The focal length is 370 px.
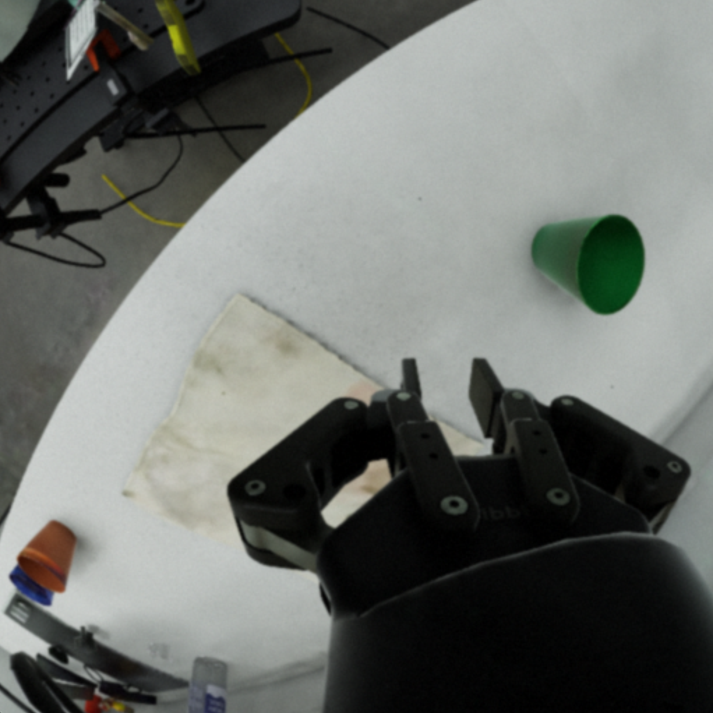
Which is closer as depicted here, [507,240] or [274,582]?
[507,240]

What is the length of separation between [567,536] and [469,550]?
2.4 cm

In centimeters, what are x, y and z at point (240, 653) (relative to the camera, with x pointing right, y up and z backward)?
(-23.4, -58.0, -53.6)

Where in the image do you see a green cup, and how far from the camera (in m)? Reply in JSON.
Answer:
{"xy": [614, 261], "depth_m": 0.255}

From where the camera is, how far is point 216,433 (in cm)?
32.9

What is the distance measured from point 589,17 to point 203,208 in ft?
1.381

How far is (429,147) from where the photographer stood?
0.835 ft

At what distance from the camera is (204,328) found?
0.959 ft

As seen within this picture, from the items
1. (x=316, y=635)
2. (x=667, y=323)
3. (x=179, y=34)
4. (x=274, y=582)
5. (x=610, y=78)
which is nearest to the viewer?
(x=179, y=34)

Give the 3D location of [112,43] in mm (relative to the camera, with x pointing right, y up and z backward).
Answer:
(-248, 296, -211)

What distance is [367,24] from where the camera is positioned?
83.8cm

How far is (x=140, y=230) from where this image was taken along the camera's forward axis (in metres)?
1.025

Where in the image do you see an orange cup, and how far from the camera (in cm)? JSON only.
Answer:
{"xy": [60, 546], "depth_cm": 33.6}

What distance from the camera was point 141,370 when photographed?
0.300 meters

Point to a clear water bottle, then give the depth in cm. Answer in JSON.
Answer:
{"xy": [207, 703], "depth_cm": 43.5}

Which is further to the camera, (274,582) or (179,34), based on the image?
(274,582)

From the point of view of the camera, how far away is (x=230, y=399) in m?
0.318

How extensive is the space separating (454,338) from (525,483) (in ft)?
0.815

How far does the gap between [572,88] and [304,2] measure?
43.36 inches

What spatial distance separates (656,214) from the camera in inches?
11.54
